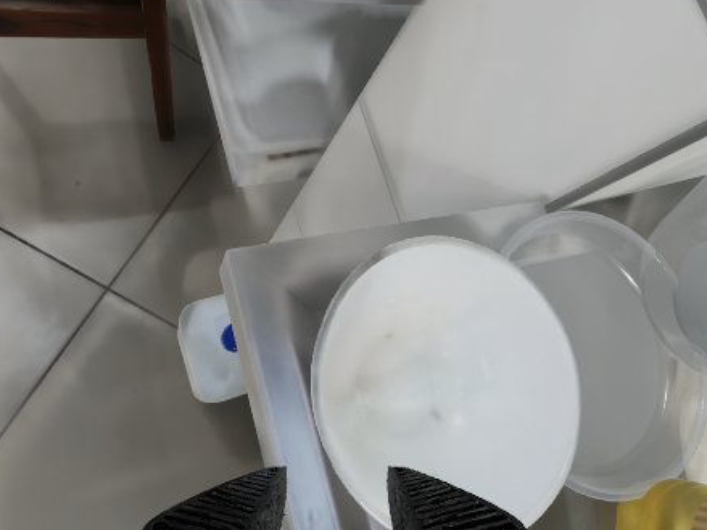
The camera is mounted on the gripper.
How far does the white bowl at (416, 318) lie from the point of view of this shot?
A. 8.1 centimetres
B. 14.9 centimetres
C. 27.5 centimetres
C.
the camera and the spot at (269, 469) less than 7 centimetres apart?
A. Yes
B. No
B.
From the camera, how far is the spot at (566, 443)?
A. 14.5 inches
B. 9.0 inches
B.
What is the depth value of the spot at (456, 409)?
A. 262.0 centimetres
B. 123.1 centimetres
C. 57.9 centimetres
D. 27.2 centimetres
D.
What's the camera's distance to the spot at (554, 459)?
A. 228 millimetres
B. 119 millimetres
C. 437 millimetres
A.
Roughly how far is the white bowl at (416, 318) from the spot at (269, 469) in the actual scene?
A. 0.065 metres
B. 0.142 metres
B.
